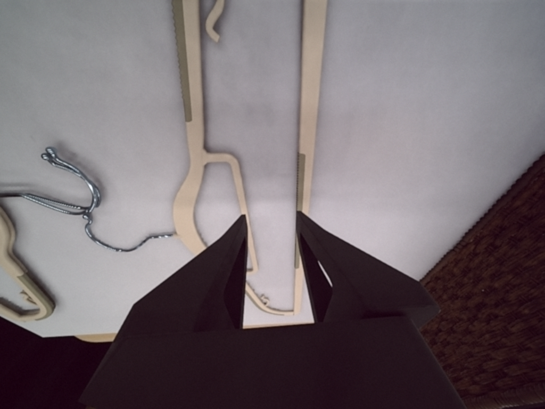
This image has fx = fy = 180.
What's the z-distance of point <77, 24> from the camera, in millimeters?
~88 millimeters
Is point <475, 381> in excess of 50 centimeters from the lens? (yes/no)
no
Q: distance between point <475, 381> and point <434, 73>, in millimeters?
~322 millimeters
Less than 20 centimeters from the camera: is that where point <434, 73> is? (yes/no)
yes
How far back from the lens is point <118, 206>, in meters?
~0.153 meters
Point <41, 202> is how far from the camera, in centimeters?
~13.2 centimeters
